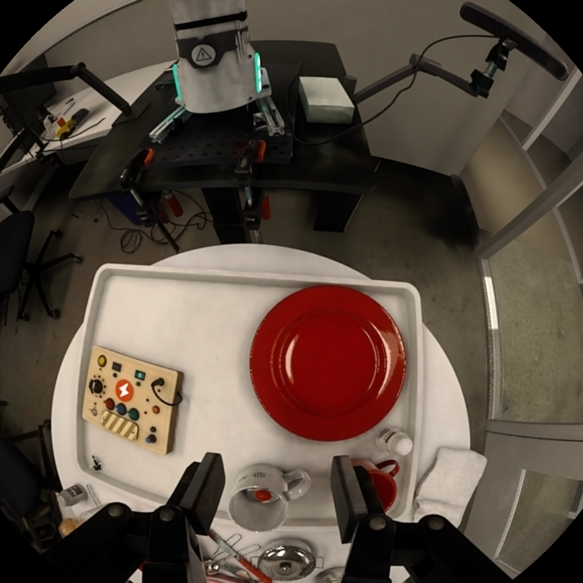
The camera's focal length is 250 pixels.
From where this photo was taken, how far away is the white mug near (269,479)? (in centimeters) -> 28
Can you tell how far the small white bottle near (393,444) is from the camera? (in centimeters) -> 30
For this image, determine the depth of the desk chair near (12,246). (in centimeters) -> 77
Work out how far the white towel near (442,483) is from the desk chair near (12,246). (in centimeters) -> 204
